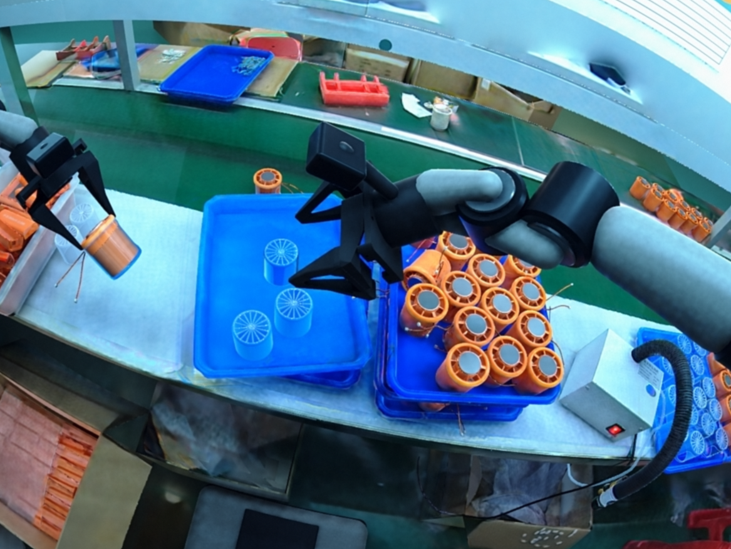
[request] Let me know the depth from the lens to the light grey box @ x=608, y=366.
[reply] 598 millimeters.
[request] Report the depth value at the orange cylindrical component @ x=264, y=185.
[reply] 768 millimeters.
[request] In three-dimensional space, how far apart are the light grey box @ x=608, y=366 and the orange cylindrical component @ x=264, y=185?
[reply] 721 millimeters.
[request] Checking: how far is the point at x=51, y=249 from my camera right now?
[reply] 632 millimeters.
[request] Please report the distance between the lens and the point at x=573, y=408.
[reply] 646 millimeters.
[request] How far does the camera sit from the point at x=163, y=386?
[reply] 889 millimeters.
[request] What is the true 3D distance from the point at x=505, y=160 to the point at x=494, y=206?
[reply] 892 millimeters.
